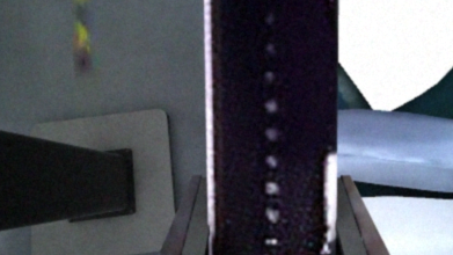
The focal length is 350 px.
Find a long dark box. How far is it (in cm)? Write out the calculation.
Location: (254, 128)
Endpoints: (205, 97), (338, 97)
Span in pixels = 338 - 205 = 133 px
Real span: about 4.7 cm
Depth = focal length * real span / span in pixels = 350 * 4.7 / 133 = 12.4 cm
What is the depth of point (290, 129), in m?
0.123
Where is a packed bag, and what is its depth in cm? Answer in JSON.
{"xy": [395, 161], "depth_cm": 23.6}
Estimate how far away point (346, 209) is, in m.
0.135
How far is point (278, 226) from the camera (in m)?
0.126
